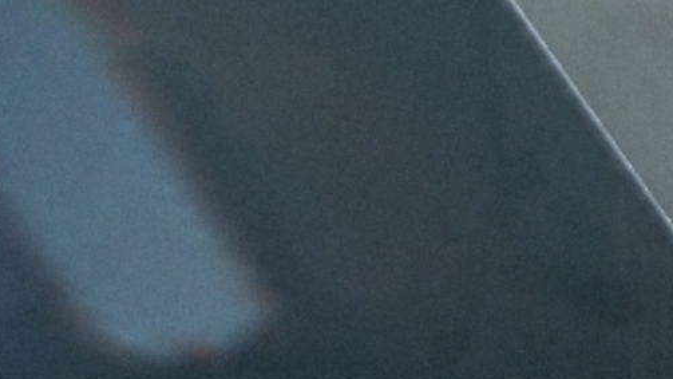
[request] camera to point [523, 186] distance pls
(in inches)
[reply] 20.0
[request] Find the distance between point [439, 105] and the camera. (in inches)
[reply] 20.5
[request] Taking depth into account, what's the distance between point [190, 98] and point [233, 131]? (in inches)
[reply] 0.3
